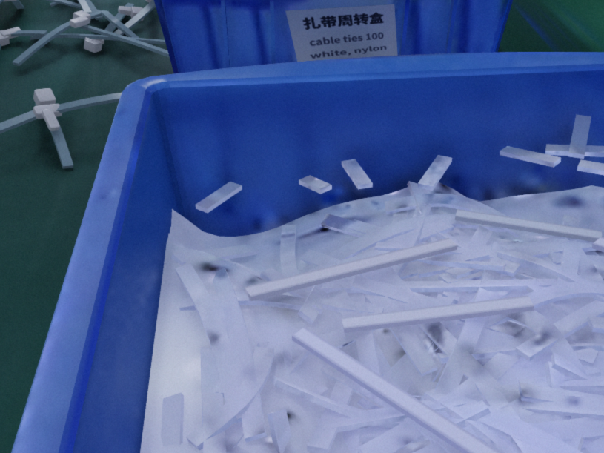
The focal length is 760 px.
distance camera the thin white strip at (505, 308)
Roughly is fine. Use a full sentence. In this image, the depth of the thin white strip at (505, 308) is roughly 18 centimeters.
Along the viewing direction, how far away is point (130, 24)? Roughly is fine. Use a full sentence. Seen from the camera, point (130, 24) lies at a depth of 50 centimeters.
Give the range difference of point (236, 182) relative to point (450, 379). Roughly is fine. Use a full sentence. Relative to point (450, 379), point (236, 182) is further back by 7 centimeters.
From the camera's point of view, is point (135, 124) or point (376, 374) farther away? Use a full sentence. Given point (376, 374) and point (135, 124), the farther one from the lens is point (135, 124).
What's the camera's distance to point (496, 60)? Roughly is fine. Use a full sentence. Measured from the camera, point (496, 60) is 23 centimeters away.
Compute the norm of the vector from point (130, 24) to the thin white strip at (505, 308). Roughly is fine. Use a full sentence. Measured point to point, point (130, 24) and the thin white strip at (505, 308) are 39 centimeters apart.
